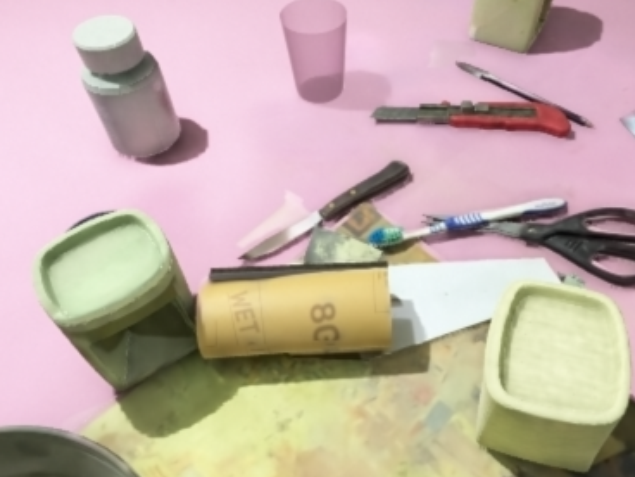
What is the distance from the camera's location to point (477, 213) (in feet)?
1.52

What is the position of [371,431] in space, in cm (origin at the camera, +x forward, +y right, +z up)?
(37.1, 4.3, -13.2)

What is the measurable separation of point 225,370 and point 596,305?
0.848 ft

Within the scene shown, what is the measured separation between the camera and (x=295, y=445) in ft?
1.22

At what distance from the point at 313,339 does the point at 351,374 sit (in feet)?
0.15

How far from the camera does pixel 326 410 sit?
1.258 feet

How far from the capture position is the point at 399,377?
392 millimetres

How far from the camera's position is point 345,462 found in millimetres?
360

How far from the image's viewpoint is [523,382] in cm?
29.6

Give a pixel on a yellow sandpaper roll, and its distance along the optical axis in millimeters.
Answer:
[342,318], 372 millimeters

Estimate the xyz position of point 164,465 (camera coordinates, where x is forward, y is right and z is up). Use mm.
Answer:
(373, -94, -150)

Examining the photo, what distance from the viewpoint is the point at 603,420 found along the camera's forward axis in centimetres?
26.6

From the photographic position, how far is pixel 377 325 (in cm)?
37.2
